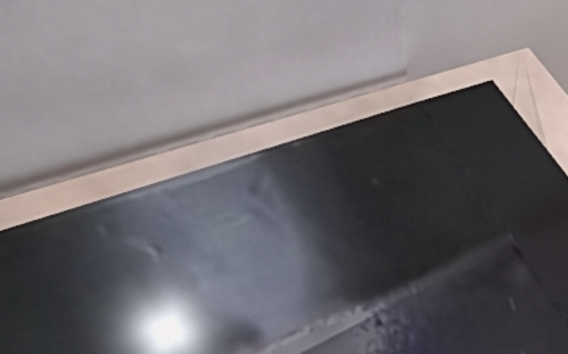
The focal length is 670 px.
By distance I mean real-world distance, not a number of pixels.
1. Q: distance between pixel (60, 7) and pixel (142, 220)?
About 10.7 cm
2. is pixel (530, 309) nearer to camera compared to pixel (7, 70)
No
3. Identify the one closer to the camera: pixel (142, 220) or pixel (401, 72).
Pixel (142, 220)
4. How far is pixel (301, 13) from pixel (7, 70)?
About 12.4 cm
